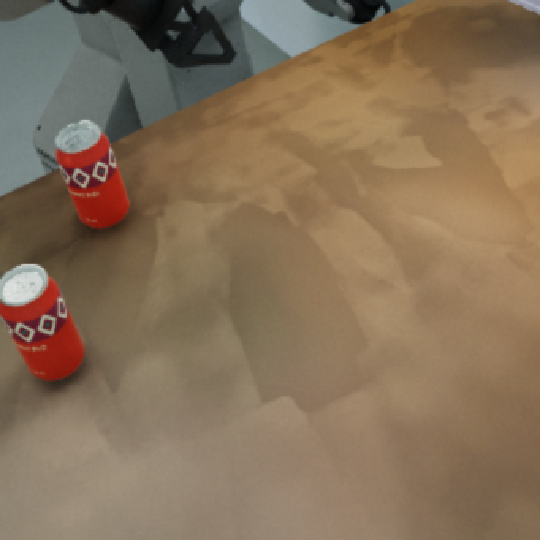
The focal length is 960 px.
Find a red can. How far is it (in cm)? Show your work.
Location: (86, 182)
Endpoints: (72, 123), (111, 226)
Size in pixels = √((111 − 72)² + (226 − 123)²) = 110 px
Real size ≈ 12.9 cm
Depth = focal length × real size / size in pixels = 960 × 12.9 / 110 = 112.6 cm
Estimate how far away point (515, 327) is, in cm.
93.2
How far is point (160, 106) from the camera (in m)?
1.81
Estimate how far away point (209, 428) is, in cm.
93.3
